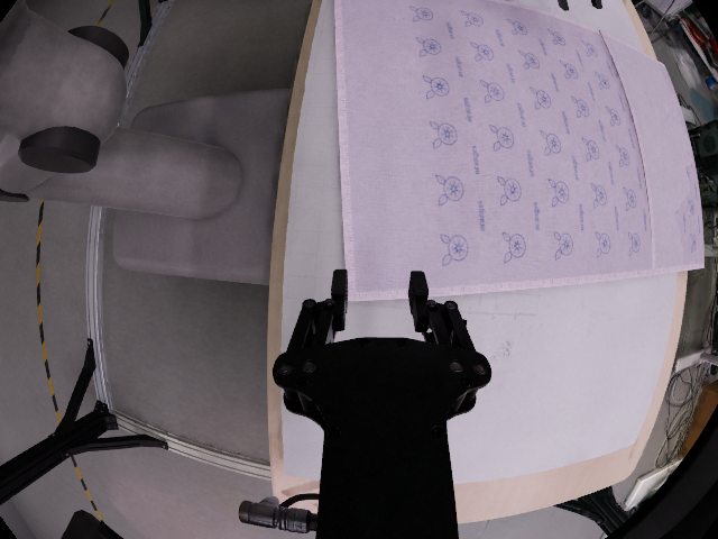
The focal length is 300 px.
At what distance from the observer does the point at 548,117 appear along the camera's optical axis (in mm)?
241

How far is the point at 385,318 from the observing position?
25.6 centimetres

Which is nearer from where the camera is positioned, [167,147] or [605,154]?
[605,154]

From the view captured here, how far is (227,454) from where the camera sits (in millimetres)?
918

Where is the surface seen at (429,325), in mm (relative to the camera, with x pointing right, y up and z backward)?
(37, -29, -152)

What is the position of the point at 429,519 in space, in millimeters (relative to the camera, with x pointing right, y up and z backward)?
(21, -75, -67)

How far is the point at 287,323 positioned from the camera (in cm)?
25.8

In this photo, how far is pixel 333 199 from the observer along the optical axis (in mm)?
252

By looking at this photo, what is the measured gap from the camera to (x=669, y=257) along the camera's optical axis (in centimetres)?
24.3

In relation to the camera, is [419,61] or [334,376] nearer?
[334,376]

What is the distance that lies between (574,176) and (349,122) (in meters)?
0.233

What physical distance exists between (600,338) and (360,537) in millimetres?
330

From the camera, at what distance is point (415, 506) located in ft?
0.232

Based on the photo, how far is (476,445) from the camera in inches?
10.28

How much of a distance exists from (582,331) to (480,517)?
0.922 feet

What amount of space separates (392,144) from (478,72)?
0.128 m

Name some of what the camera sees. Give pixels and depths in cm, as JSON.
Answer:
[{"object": "lilac towel", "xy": [498, 125], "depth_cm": 24.3}]

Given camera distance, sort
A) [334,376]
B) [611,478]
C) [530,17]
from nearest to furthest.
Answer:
[334,376] < [530,17] < [611,478]
